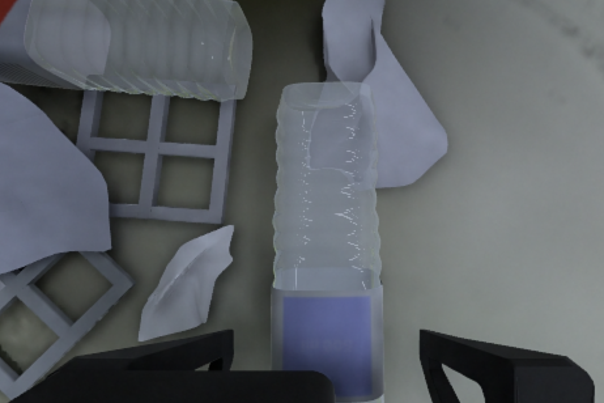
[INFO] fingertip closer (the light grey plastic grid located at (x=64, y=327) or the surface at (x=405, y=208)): surface at (x=405, y=208)
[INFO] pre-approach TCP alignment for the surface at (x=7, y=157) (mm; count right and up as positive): [-173, 90]
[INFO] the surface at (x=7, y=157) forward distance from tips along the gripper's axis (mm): 20
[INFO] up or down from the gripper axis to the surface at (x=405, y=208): up
